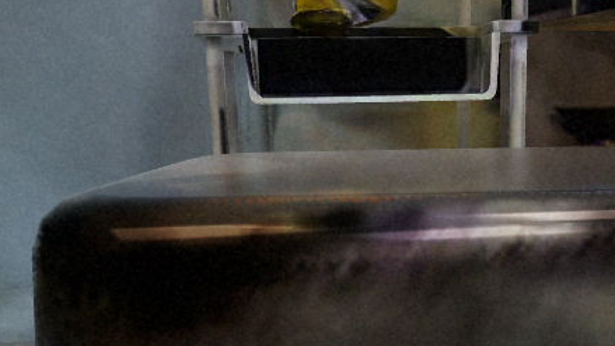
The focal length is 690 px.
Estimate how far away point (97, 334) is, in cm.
21.8
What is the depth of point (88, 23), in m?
0.83
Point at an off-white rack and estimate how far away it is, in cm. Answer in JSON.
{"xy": [217, 25], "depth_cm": 59.7}
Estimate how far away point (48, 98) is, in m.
0.83
